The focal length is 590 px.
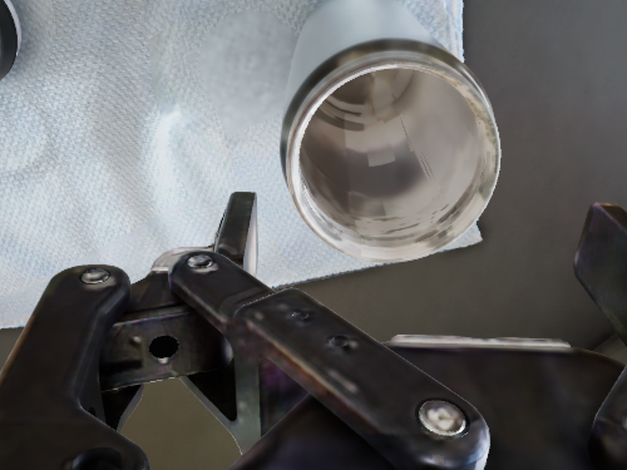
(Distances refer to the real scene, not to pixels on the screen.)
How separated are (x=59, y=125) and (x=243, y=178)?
0.134m

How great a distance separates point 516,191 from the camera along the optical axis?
1.460 ft

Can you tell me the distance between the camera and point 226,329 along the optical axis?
3.81 inches

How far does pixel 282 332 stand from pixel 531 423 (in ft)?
0.119

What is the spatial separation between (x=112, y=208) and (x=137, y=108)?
84mm

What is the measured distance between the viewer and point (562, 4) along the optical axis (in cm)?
38.6

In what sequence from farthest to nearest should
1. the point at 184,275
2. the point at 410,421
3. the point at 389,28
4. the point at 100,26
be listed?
the point at 100,26 → the point at 389,28 → the point at 184,275 → the point at 410,421

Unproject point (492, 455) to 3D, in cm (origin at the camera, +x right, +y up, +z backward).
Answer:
(2.3, -2.8, -7.5)

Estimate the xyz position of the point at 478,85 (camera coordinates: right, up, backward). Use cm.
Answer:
(5.8, 5.3, -21.1)

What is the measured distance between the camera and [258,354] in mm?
90

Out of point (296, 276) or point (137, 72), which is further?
point (296, 276)

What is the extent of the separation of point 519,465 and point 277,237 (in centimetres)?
38.6

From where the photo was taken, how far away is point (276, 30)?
1.280 ft

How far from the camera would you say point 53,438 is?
0.072m

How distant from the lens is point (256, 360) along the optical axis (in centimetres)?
9.2

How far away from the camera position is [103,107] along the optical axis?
41.1 centimetres

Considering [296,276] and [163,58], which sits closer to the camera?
[163,58]

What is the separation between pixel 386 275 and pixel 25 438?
417mm

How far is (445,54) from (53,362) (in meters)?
0.168

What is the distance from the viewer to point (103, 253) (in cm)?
46.5

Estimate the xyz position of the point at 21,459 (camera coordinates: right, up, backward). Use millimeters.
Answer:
(-34, -26, -69)

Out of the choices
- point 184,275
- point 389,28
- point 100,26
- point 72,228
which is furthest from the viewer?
point 72,228

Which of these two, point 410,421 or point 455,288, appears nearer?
point 410,421
